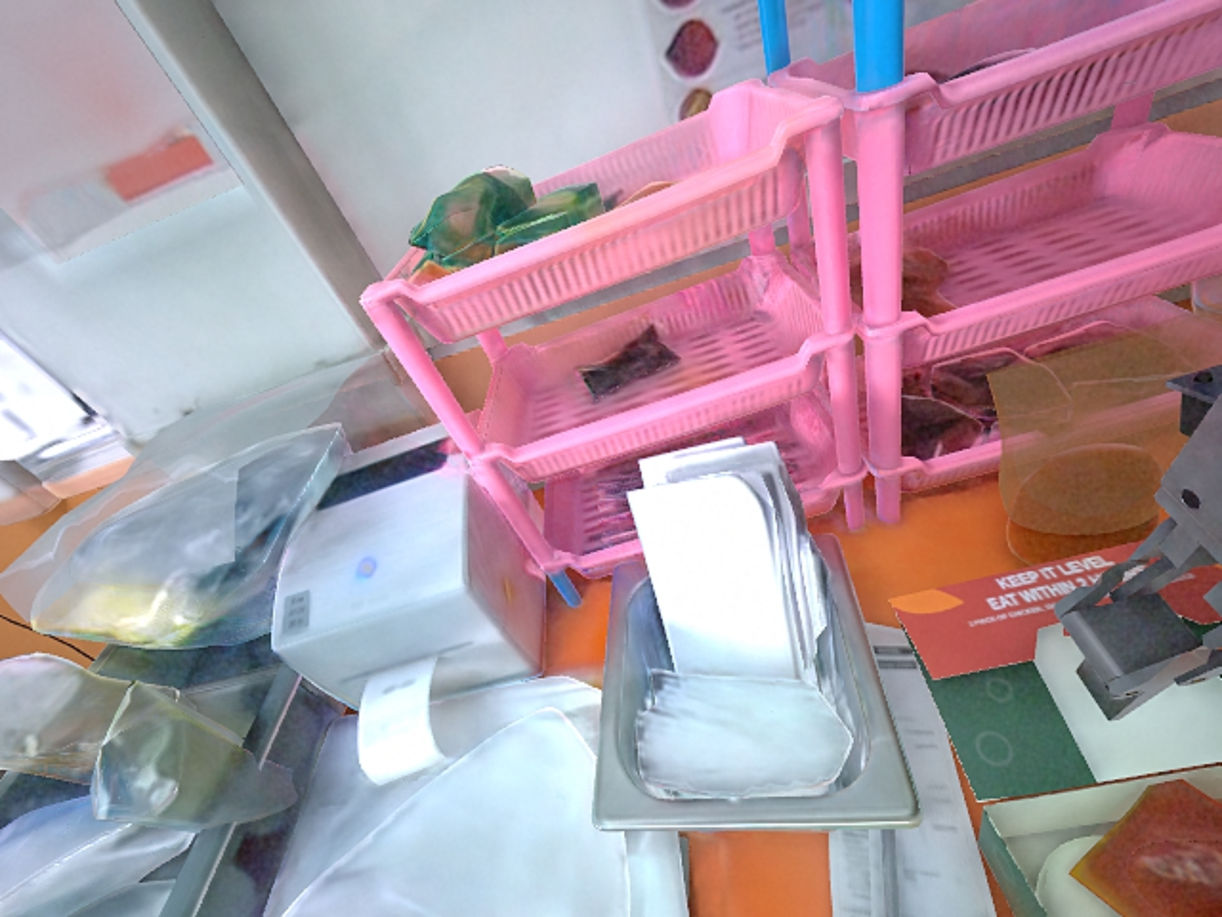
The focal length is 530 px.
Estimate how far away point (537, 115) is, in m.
0.525
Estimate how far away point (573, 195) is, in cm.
38.9
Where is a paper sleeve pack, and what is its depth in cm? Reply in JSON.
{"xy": [799, 581], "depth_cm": 34.4}
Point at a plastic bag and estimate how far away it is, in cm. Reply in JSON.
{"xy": [201, 757], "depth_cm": 33.1}
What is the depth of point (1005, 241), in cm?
47.6
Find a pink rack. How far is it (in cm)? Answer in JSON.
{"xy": [745, 358], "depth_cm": 47.1}
